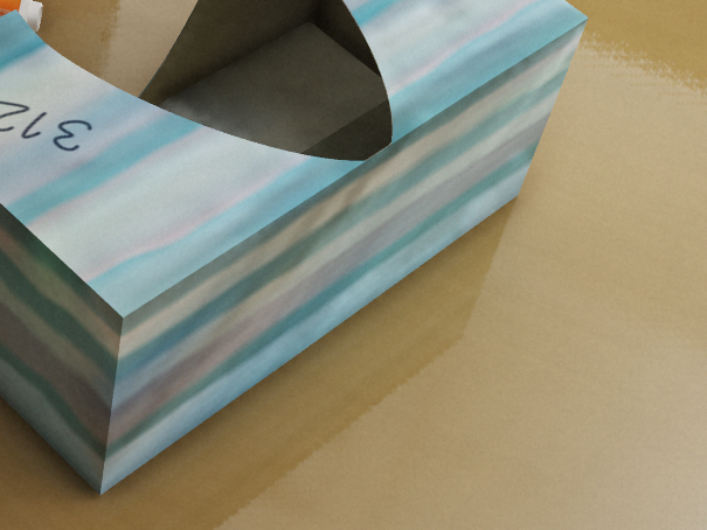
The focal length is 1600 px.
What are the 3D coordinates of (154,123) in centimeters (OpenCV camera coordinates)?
(-6.3, -4.5, 50.3)

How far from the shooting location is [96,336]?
1.538ft

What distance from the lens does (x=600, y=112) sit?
0.692 m

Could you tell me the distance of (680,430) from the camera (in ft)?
1.926

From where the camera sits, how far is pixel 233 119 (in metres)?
0.630

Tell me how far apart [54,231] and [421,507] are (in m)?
0.164

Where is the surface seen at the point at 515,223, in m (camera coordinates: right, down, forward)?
(0.065, -0.017, 0.640)

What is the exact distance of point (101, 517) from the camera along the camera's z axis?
0.518m

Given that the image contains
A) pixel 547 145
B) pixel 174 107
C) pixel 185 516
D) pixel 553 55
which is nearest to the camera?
pixel 185 516

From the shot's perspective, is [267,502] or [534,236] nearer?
[267,502]

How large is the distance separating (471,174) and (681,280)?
105mm

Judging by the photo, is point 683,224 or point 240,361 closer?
point 240,361

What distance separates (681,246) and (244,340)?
0.687 ft

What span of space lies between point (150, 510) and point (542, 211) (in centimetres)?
21.5

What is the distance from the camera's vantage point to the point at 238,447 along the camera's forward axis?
546 millimetres

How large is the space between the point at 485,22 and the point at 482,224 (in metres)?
0.099

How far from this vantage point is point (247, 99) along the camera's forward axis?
0.638m

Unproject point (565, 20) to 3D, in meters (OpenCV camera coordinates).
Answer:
(0.076, -0.088, 0.574)

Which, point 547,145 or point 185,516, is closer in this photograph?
point 185,516

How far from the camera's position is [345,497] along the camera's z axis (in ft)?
1.774

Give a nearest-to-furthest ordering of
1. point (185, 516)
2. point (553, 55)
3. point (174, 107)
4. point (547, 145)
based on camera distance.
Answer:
point (185, 516), point (553, 55), point (174, 107), point (547, 145)

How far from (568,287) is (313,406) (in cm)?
12.2

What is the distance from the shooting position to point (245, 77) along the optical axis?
647mm
